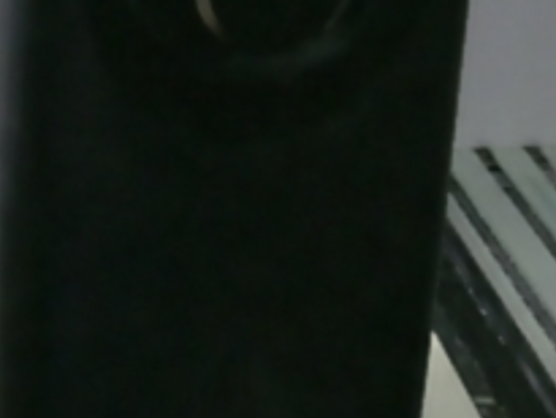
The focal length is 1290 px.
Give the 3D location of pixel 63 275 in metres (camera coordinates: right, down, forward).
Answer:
(-0.008, 0.002, 0.048)

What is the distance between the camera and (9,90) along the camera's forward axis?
0.05 meters

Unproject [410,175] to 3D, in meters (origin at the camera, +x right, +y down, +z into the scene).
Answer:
(0.005, -0.001, 0.048)

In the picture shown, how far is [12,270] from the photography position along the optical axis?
4.8cm

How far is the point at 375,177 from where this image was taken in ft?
0.16

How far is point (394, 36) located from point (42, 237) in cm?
1.5

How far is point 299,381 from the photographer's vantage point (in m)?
0.05

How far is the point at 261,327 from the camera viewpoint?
0.160 ft

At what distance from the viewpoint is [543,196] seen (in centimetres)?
70.7

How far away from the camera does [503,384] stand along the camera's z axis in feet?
1.91

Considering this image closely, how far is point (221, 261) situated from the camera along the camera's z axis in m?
0.05

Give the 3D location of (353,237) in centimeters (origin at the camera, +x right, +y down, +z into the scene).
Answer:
(0.3, 0.1, 4.8)

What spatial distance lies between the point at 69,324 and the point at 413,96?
0.01 metres

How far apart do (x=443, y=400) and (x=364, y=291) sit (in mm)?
501

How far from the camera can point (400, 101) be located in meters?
0.05
